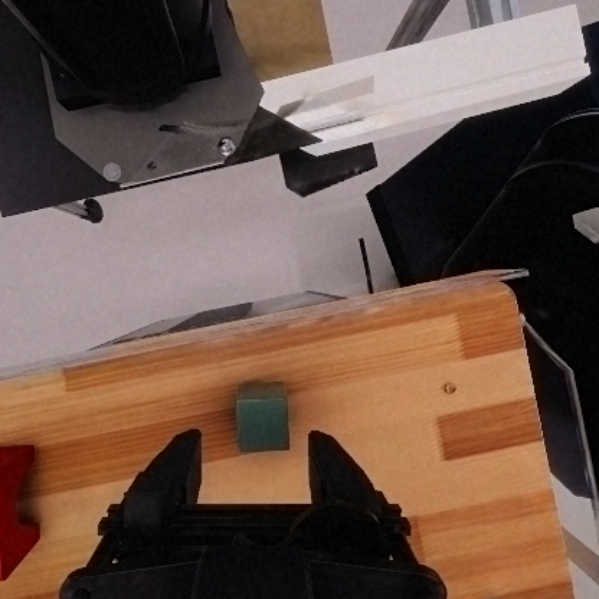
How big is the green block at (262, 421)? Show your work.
Physical size ≈ 3.7 cm
Edges: (260, 383), (264, 451)
Apparent size = √((264 - 260)² + (451 - 383)²) = 68 px
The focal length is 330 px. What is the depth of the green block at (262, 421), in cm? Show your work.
Distance = focal length · physical size / apparent size = 330 · 3.7 / 68 = 18.0 cm
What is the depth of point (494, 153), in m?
0.367
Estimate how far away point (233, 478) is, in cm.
20.6
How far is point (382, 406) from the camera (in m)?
0.206
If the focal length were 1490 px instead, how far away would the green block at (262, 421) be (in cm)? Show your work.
Distance = focal length · physical size / apparent size = 1490 · 3.7 / 68 = 81.1 cm
